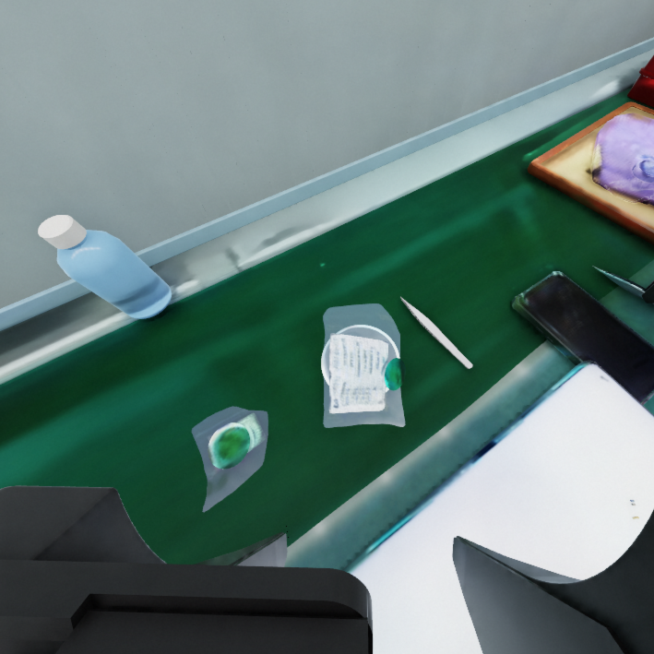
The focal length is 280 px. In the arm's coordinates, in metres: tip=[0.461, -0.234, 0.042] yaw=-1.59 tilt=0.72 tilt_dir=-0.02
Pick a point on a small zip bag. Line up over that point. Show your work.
Small zip bag: pixel (230, 429)
Going straight down, the gripper lands at: (366, 508)
Offset right in the picture ≈ -0.133 m
Offset up in the picture ≈ 0.060 m
Picture right, in the arm's axes = (cos(yaw), sin(yaw)) = (cos(-1.59), sin(-1.59)) = (-0.019, -1.000)
Picture up, in the arm's axes = (-sin(yaw), cos(yaw)) = (1.000, -0.019)
Move = offset right * picture right + offset up * picture up = -0.133 * (-0.019, -1.000) + 0.060 * (1.000, -0.019) = (0.063, 0.132) m
New position = tip + move = (0.461, -0.234) + (0.063, 0.132) = (0.524, -0.102) m
Length of the move = sqrt(0.063^2 + 0.132^2) = 0.146 m
Lined up before moving (within 0.02 m)? 0.146 >= 0.02, so no
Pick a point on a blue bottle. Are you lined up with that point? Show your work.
Blue bottle: pixel (89, 267)
Going straight down, the gripper lands at: (366, 508)
Offset right in the picture ≈ -0.251 m
Offset up in the picture ≈ 0.184 m
Picture right, in the arm's axes = (cos(yaw), sin(yaw)) = (cos(-1.59), sin(-1.59)) = (-0.019, -1.000)
Picture up, in the arm's axes = (-sin(yaw), cos(yaw)) = (1.000, -0.019)
Move = offset right * picture right + offset up * picture up = -0.251 * (-0.019, -1.000) + 0.184 * (1.000, -0.019) = (0.189, 0.248) m
New position = tip + move = (0.461, -0.234) + (0.189, 0.248) = (0.650, 0.014) m
Length of the move = sqrt(0.189^2 + 0.248^2) = 0.312 m
Lined up (within 0.02 m)? 0.312 >= 0.02, so no
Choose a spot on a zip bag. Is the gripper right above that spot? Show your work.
Zip bag: pixel (350, 398)
Going straight down, the gripper lands at: (366, 508)
Offset right in the picture ≈ -0.015 m
Offset up in the picture ≈ 0.082 m
Picture right, in the arm's axes = (cos(yaw), sin(yaw)) = (cos(-1.59), sin(-1.59)) = (-0.019, -1.000)
Picture up, in the arm's axes = (-sin(yaw), cos(yaw)) = (1.000, -0.019)
Move = offset right * picture right + offset up * picture up = -0.015 * (-0.019, -1.000) + 0.082 * (1.000, -0.019) = (0.082, 0.013) m
New position = tip + move = (0.461, -0.234) + (0.082, 0.013) = (0.543, -0.221) m
Length of the move = sqrt(0.082^2 + 0.013^2) = 0.083 m
Lined up (within 0.02 m)? 0.083 >= 0.02, so no
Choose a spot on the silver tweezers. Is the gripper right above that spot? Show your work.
Silver tweezers: pixel (434, 332)
Going straight down, the gripper lands at: (366, 508)
Offset right in the picture ≈ 0.079 m
Offset up in the picture ≈ 0.164 m
Picture right, in the arm's axes = (cos(yaw), sin(yaw)) = (cos(-1.59), sin(-1.59)) = (-0.019, -1.000)
Picture up, in the arm's axes = (-sin(yaw), cos(yaw)) = (1.000, -0.019)
Move = offset right * picture right + offset up * picture up = 0.079 * (-0.019, -1.000) + 0.164 * (1.000, -0.019) = (0.162, -0.082) m
New position = tip + move = (0.461, -0.234) + (0.162, -0.082) = (0.623, -0.316) m
Length of the move = sqrt(0.162^2 + (-0.082)^2) = 0.182 m
Lined up (within 0.02 m)? 0.182 >= 0.02, so no
